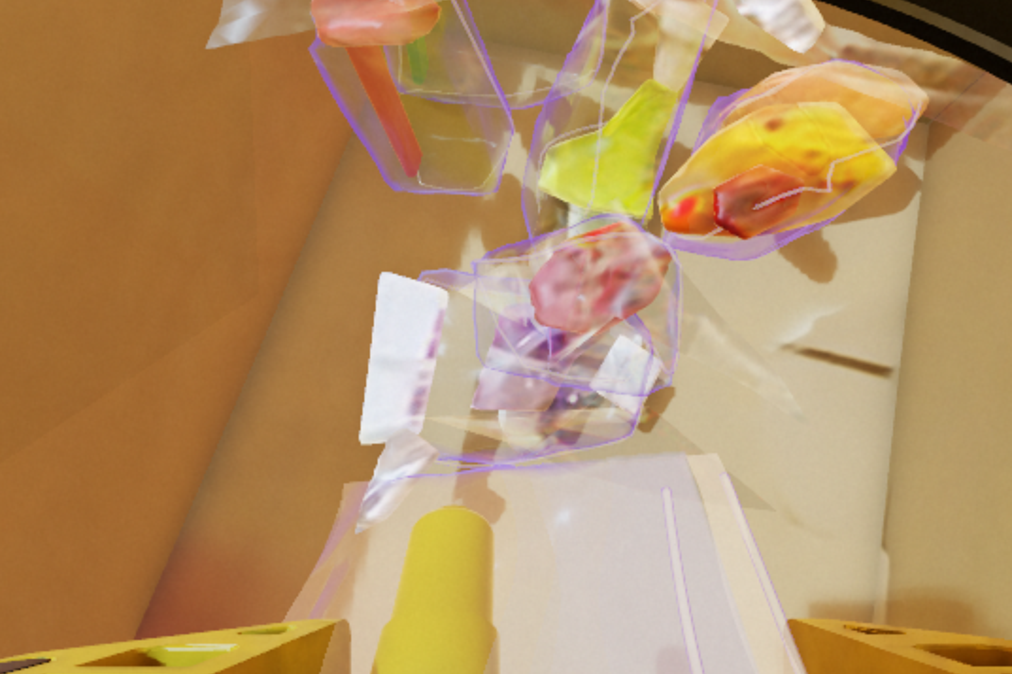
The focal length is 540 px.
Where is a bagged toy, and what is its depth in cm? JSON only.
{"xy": [784, 182], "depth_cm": 19.0}
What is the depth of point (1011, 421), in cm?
17.5
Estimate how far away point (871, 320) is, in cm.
25.0
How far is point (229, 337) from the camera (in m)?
0.234
